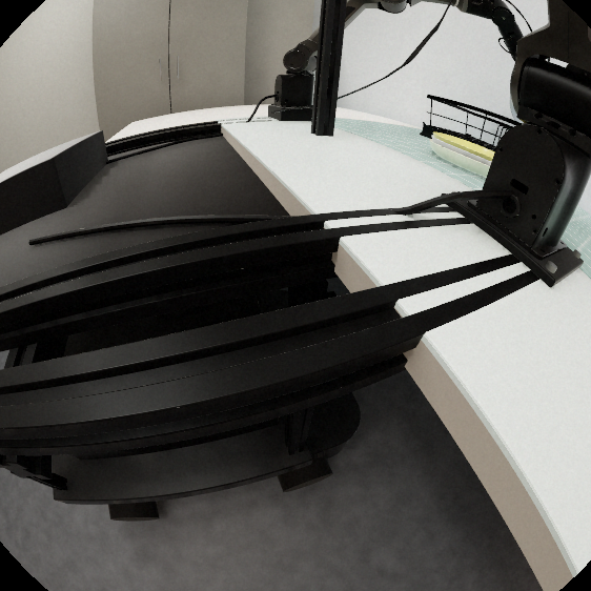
Please report the distance between the lens and the yellow plate near (487, 153). No need to be exact.

Around 40 centimeters

Please report the distance between the lens and the pale green plate near (457, 158). No need to be exact.

Around 32 centimeters

Please report the distance between the lens and the black dish rack near (468, 111). No need to be exact.

Around 63 centimeters

Please report the distance between the lens and point (215, 64). No need to be exact.

Around 110 centimeters

